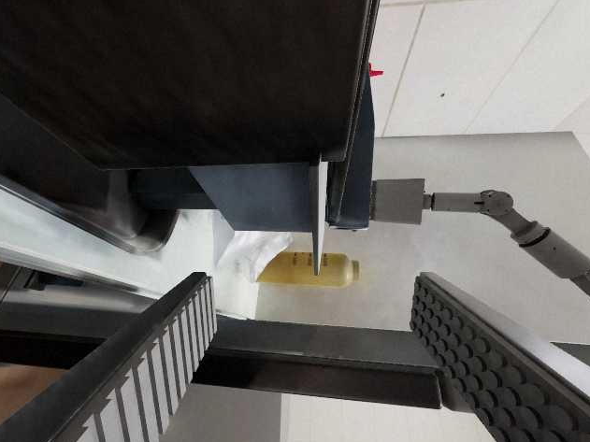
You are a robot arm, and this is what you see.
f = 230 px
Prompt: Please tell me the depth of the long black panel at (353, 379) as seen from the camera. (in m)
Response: 0.524 meters.

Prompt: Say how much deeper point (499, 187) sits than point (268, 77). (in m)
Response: 0.613 meters.

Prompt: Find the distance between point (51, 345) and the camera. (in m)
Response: 0.621 meters.

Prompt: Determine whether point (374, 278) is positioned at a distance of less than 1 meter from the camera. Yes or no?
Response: Yes.

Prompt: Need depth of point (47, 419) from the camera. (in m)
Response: 0.032 meters.

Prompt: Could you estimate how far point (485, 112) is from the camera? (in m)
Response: 0.689 meters.

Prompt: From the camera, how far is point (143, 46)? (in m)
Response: 0.043 meters.

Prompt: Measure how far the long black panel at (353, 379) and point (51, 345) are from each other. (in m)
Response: 0.815 meters.

